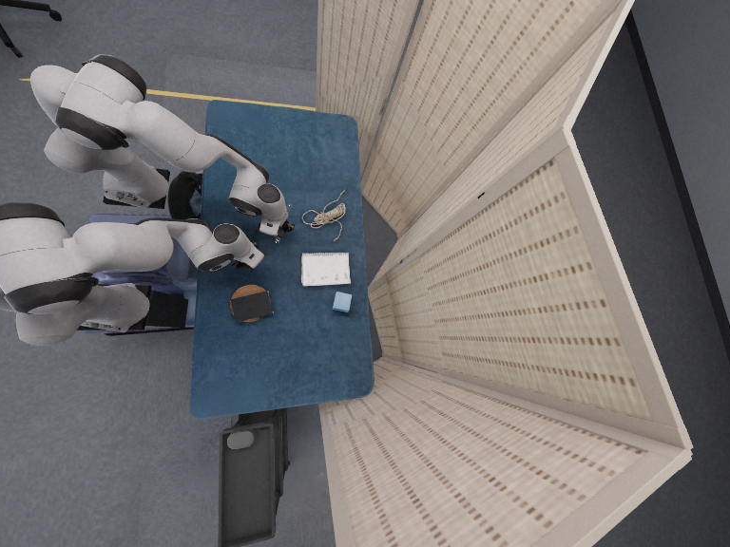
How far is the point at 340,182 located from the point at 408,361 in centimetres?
97.1

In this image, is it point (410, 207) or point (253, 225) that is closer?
point (253, 225)

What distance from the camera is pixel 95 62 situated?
68.2 cm

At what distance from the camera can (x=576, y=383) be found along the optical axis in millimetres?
517

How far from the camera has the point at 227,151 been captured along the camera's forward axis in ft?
2.965

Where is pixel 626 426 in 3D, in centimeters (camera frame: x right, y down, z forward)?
(42.7, 25.0, 43.5)

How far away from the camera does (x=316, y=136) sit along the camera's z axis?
1.460m

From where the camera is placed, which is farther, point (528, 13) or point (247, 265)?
point (247, 265)

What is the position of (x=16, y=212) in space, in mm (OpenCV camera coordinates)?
(-631, -112, 571)

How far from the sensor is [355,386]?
124.7cm

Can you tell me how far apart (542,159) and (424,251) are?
55.7 cm

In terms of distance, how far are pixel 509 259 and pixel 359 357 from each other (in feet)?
2.762

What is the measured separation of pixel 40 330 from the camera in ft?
2.561

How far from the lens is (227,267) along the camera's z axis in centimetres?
126.2

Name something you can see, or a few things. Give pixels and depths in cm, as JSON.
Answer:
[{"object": "white spiral notebook", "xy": [330, 273], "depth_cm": 131.9}, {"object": "flat box", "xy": [259, 309], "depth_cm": 122.2}, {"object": "trolley", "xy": [247, 514], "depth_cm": 117.0}]

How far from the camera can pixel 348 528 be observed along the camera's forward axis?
1.645 feet

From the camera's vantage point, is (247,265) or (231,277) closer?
(247,265)

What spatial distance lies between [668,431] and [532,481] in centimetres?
20.5
